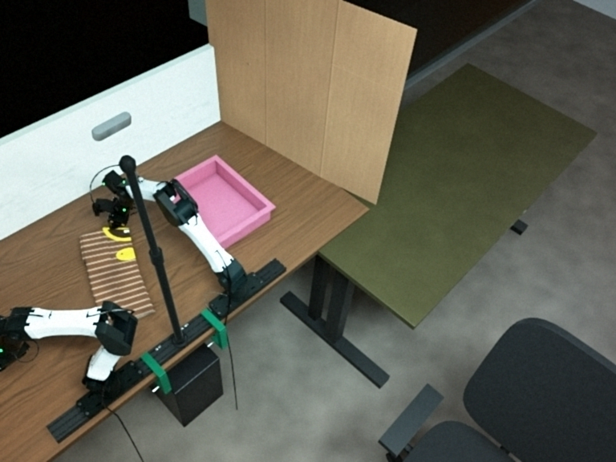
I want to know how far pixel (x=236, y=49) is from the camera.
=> approx. 218 centimetres
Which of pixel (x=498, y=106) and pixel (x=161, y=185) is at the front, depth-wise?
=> pixel (x=161, y=185)
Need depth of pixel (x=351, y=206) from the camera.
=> approx. 228 centimetres
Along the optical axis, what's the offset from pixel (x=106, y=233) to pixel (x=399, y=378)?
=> approx. 53 centimetres
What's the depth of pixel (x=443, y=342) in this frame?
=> approx. 276 centimetres
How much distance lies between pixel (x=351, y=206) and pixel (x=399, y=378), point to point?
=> approx. 89 centimetres
